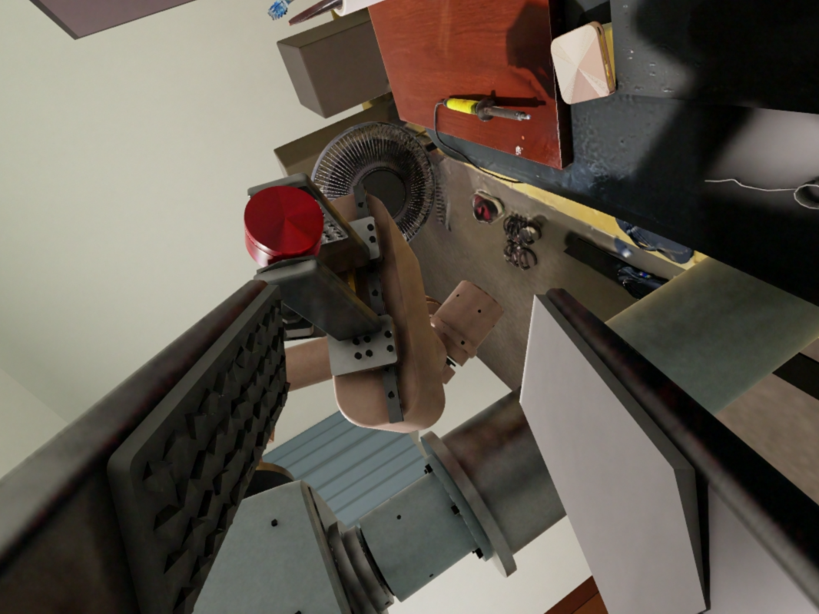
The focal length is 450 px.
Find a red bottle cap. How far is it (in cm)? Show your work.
Location: (270, 231)
Endpoints: (244, 231), (323, 216)
Size in the image = √((323 - 244)² + (231 - 216)²) = 80 px
Actual size ≈ 3.0 cm
Depth = focal length · actual size / size in the image = 450 · 3.0 / 80 = 16.9 cm
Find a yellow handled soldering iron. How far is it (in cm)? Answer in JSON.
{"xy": [485, 111], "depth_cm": 53.3}
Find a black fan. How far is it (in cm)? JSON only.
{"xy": [392, 177], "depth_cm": 122.6}
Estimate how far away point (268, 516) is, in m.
0.507
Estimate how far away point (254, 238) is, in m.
0.165
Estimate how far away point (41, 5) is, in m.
0.500
